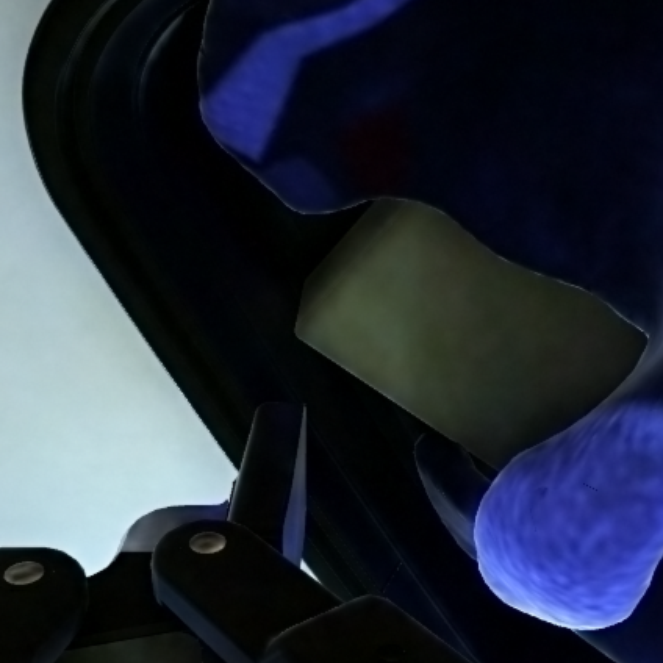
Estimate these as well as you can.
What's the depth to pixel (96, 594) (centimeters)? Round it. About 11 cm from the camera.
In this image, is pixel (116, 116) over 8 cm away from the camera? yes
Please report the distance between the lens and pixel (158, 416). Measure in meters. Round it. Somewhere near 0.27 m.
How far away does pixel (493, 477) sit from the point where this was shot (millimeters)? It's 271 mm away.
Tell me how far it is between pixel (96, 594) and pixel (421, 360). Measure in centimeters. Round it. approx 12 cm
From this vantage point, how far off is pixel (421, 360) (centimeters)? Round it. About 22 cm.
